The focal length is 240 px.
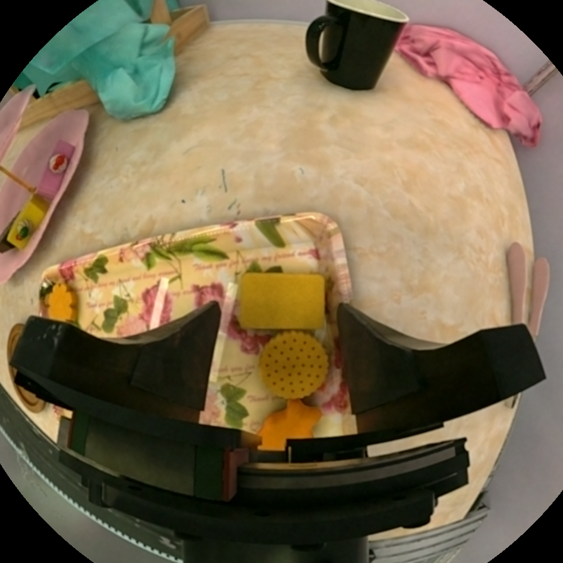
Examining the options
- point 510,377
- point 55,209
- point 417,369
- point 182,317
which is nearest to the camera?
point 510,377

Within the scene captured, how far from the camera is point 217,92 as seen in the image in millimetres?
203

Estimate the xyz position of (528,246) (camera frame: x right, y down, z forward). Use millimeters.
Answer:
(313, -46, 178)

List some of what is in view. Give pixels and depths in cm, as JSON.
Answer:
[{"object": "black mug", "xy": [359, 29], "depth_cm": 11.8}, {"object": "pink cloth", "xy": [444, 66], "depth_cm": 19.2}, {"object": "rectangular yellow biscuit", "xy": [287, 297], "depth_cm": 15.5}, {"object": "round yellow biscuit", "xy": [293, 360], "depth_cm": 14.8}, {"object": "yellow cake block", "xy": [36, 216], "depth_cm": 15.8}, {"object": "flower-shaped toy food", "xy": [65, 293], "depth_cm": 15.7}]

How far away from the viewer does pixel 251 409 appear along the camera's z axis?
155 millimetres

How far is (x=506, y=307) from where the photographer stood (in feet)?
0.548

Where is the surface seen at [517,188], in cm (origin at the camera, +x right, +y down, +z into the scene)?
(32.6, -13.2, 19.0)

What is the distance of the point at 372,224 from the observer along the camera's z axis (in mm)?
178

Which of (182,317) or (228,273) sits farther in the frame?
(228,273)

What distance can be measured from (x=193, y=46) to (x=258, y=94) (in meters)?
0.214

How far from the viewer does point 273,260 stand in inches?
6.71

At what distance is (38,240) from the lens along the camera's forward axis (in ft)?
0.495

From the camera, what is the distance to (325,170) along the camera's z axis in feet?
0.609

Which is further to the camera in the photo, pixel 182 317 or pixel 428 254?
pixel 428 254

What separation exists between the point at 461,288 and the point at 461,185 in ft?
0.376

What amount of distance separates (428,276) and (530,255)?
19.2 cm

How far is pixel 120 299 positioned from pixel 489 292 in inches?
13.47

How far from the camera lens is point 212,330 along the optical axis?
0.132 metres
